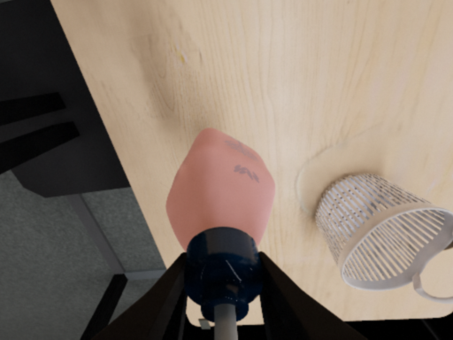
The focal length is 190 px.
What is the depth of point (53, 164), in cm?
72.6
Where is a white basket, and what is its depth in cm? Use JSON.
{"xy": [372, 194], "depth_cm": 23.6}
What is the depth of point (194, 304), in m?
0.453
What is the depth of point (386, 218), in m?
0.204
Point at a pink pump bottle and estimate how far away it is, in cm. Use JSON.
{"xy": [225, 237], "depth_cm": 8.7}
